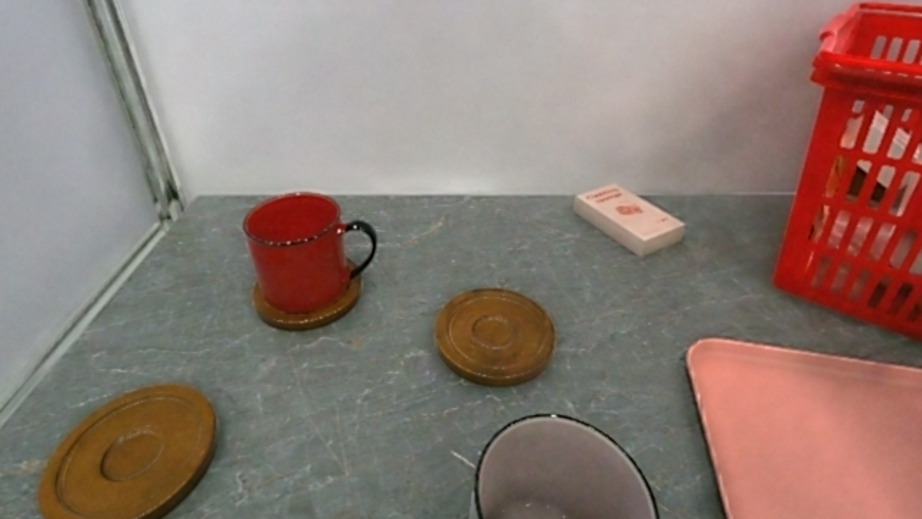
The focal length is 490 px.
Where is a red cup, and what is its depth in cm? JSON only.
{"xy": [291, 229], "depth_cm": 50.7}
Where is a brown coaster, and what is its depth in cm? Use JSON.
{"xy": [484, 329], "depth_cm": 45.2}
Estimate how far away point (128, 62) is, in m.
0.572
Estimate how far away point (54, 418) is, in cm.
38.2
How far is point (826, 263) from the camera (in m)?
0.474
